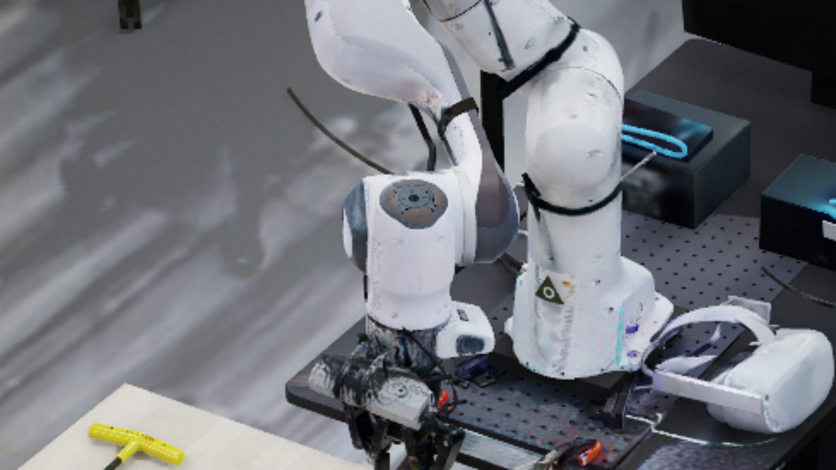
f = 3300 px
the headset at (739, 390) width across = 0.21 m
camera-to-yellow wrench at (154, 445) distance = 3.97 m
